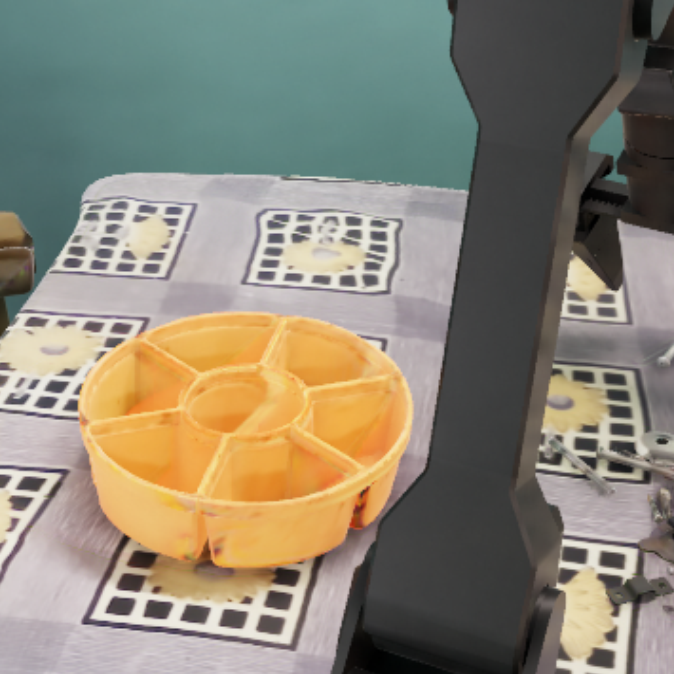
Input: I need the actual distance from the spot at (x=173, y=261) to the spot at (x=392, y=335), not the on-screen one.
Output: 8 in
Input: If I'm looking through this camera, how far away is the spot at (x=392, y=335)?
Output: 42 in
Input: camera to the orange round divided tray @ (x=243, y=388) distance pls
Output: 36 in
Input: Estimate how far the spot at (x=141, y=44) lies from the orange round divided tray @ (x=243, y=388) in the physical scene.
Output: 31 in
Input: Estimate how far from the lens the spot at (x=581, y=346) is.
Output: 41 in
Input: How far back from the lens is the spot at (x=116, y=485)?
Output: 33 in
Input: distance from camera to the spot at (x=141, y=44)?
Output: 63 in
